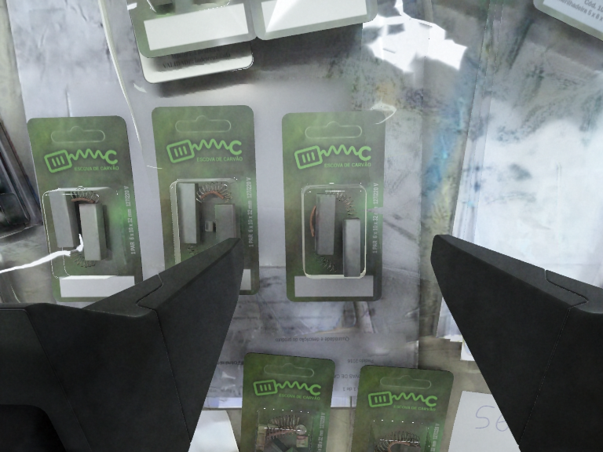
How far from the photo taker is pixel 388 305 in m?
0.189

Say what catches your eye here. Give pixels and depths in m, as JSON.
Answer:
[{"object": "green blister card", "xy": [89, 221], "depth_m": 0.173}]

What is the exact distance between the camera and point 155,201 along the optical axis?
0.183m

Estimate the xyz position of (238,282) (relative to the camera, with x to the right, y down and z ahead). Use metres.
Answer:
(-0.020, 0.018, 0.101)

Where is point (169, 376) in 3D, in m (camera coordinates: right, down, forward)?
(-0.026, 0.030, 0.064)

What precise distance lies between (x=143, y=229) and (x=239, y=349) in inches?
3.58

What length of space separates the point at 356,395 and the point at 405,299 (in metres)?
0.068

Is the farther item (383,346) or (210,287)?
(383,346)

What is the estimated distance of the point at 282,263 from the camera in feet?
0.612

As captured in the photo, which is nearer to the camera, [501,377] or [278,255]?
[501,377]

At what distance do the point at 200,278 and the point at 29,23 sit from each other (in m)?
0.193

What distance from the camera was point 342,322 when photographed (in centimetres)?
19.1

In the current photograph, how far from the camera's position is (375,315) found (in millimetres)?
190

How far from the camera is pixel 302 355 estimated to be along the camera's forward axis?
196 millimetres

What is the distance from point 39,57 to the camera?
0.566 feet

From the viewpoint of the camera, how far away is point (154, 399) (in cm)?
5.9

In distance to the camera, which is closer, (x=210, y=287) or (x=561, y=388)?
(x=561, y=388)
